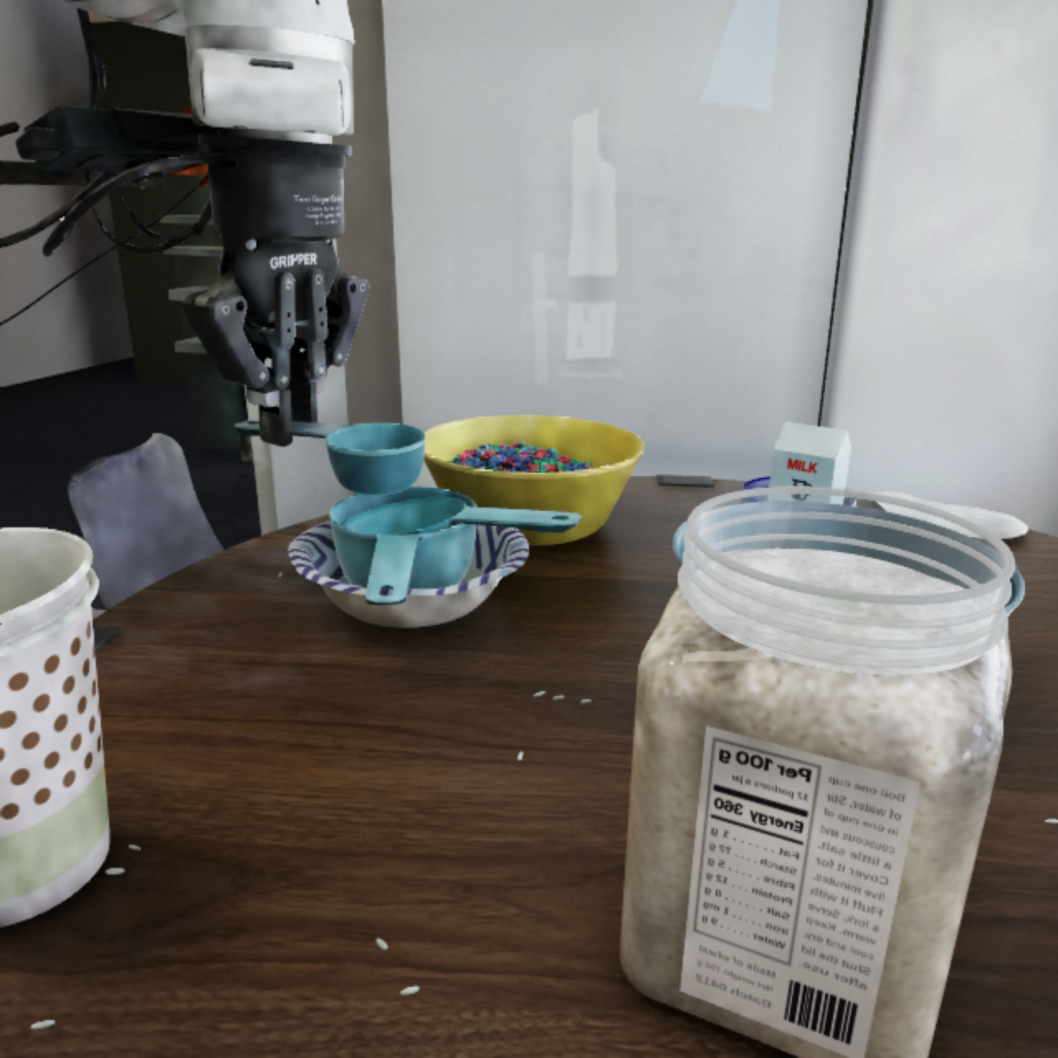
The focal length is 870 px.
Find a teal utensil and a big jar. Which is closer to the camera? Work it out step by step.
Teal utensil: pixel (381, 462), depth ≈ 50.6 cm
Big jar: pixel (835, 668), depth ≈ 22.2 cm
Compare the depths: 22.2 < 50.6
Closer: big jar
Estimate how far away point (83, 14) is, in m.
0.555
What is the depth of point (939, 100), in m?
1.620
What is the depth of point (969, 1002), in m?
0.280
